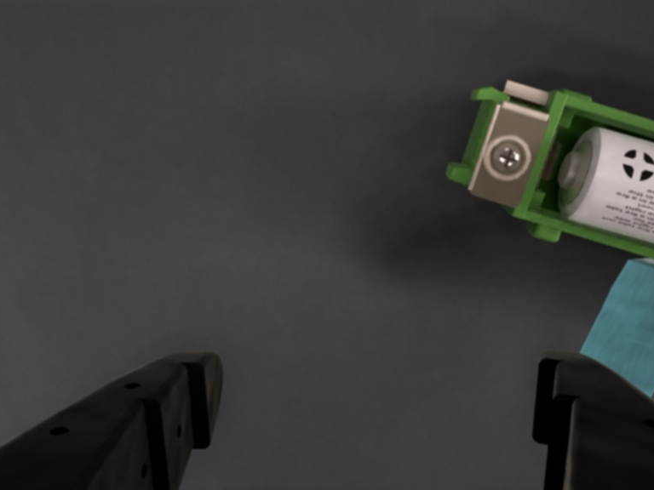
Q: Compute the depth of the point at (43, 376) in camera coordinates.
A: 5.0 inches.
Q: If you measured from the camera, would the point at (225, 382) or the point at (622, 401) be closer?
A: The point at (622, 401).
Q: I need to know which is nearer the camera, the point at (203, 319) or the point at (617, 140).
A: The point at (617, 140).
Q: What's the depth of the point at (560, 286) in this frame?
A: 4.4 inches.
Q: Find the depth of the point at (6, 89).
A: 4.5 inches.
